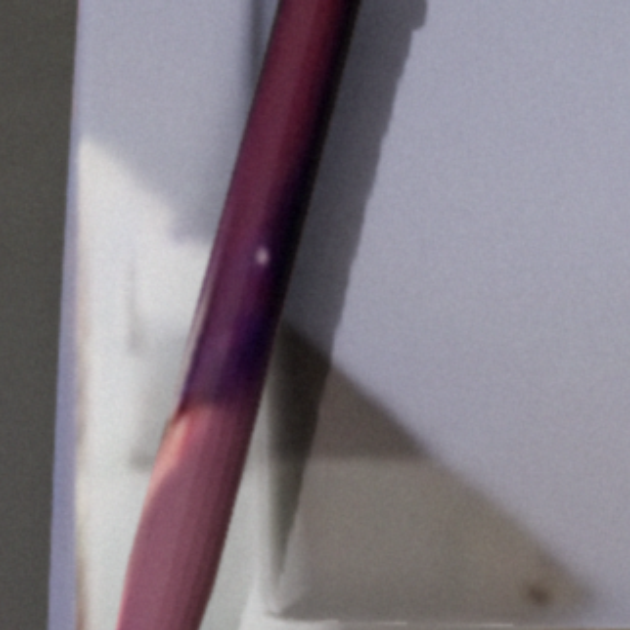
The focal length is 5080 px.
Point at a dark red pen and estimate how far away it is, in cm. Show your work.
Pixel: (237, 286)
Opposite edges: (189, 334), (273, 356)
Apparent span = sqrt((273 - 189)**2 + (356 - 334)**2) = 87 px
Real span ~ 1.0 cm
Depth = focal length * real span / apparent span = 5080 * 1.0 / 87 = 58.4 cm
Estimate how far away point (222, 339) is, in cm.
59.5
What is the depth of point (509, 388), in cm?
61.6
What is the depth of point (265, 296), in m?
0.600
